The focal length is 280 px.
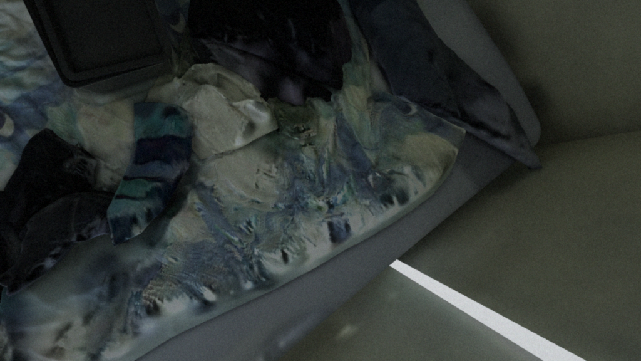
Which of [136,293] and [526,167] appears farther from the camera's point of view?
[526,167]

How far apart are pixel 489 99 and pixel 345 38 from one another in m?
0.52

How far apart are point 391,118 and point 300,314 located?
0.67 m

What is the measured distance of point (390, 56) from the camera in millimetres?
882

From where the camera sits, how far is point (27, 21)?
0.74 meters

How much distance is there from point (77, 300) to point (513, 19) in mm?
1505

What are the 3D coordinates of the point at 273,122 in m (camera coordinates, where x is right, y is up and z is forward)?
(-0.137, 0.167, 0.795)

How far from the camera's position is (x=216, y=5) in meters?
0.69

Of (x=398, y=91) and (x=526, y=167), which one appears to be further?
(x=526, y=167)

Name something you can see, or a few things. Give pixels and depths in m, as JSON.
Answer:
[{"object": "white cloth", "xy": [238, 103], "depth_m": 0.739}, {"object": "dark clothing", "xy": [42, 183], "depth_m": 0.689}]

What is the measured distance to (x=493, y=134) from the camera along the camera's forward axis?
0.93 meters

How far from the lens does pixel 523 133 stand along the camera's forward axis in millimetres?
989

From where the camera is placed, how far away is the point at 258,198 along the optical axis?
793 millimetres

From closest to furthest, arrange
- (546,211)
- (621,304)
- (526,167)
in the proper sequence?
(621,304) → (546,211) → (526,167)

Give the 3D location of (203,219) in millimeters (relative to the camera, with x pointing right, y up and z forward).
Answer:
(-321, -106, 756)

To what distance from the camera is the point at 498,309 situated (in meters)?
0.61

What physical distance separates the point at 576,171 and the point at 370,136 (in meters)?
0.65

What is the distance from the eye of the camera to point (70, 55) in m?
0.67
